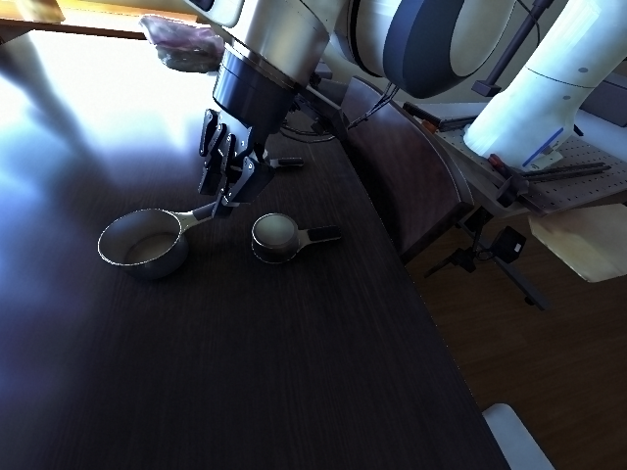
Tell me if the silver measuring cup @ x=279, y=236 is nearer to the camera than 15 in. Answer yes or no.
Yes.
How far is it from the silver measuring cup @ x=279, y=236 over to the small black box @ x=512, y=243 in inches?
15.4 in.
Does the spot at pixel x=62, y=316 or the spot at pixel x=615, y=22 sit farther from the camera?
The spot at pixel x=615, y=22.
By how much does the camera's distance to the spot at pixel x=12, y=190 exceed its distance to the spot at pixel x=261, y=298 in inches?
2.1 in.
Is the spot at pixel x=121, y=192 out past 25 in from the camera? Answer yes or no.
No.
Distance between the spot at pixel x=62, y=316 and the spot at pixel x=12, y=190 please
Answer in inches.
10.3 in.
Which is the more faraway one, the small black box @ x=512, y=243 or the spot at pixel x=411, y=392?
The small black box @ x=512, y=243.
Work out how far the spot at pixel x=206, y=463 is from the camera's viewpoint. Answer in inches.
7.5 in.
